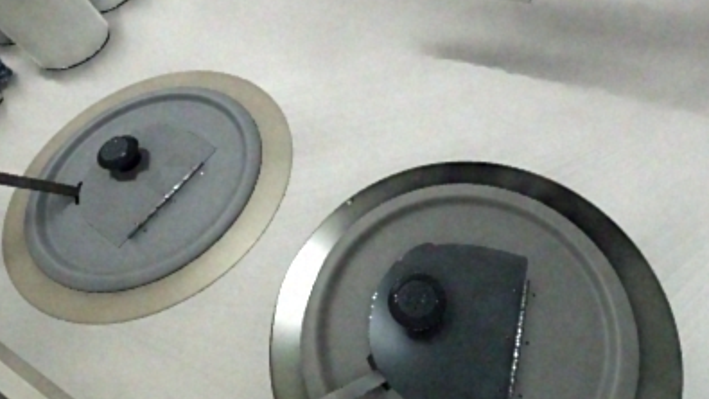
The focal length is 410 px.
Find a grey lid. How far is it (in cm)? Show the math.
Location: (122, 230)
Opposite edges: (34, 262), (251, 117)
Apparent size = √((251 - 34)² + (262 - 117)²) = 261 px
Physical size ≈ 24.4 cm
Distance = focal length · physical size / apparent size = 410 · 24.4 / 261 = 38.3 cm
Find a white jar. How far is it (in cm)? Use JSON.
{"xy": [58, 40], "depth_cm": 48.8}
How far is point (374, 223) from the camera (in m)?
0.351
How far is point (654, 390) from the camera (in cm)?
27.5
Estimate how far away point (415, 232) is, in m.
0.349
